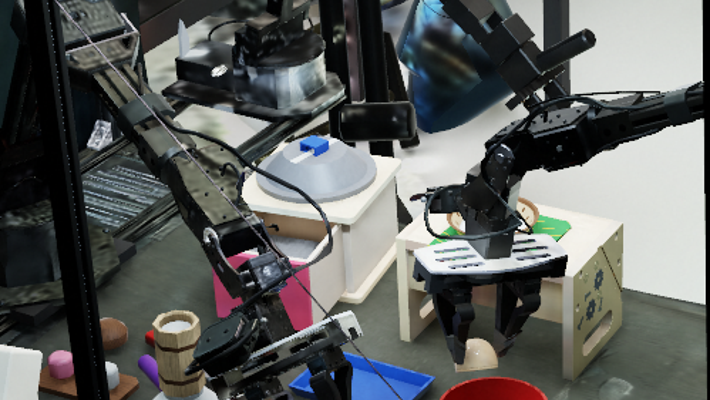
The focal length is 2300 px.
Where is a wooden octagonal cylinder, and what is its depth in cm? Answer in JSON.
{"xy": [174, 355], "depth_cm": 222.9}
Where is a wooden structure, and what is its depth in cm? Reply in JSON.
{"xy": [567, 303], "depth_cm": 236.4}
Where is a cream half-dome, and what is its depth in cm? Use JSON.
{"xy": [480, 355], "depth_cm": 222.9}
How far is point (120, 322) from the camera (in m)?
2.503
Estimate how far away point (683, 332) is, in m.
2.488
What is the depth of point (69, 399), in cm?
241.1
